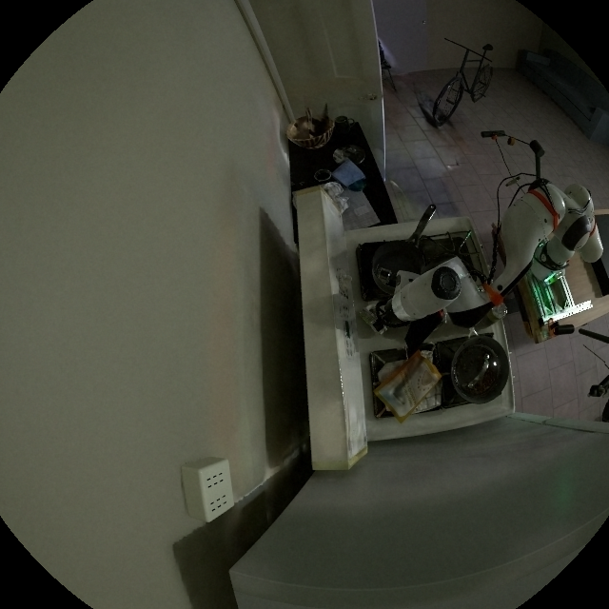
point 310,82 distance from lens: 131.3 cm
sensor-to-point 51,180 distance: 15.4 cm
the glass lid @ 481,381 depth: 61.9 cm
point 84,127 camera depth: 18.2 cm
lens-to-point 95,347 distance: 21.3 cm
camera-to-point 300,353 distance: 102.9 cm
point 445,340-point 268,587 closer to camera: point 268,587
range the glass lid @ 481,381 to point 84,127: 103.5 cm
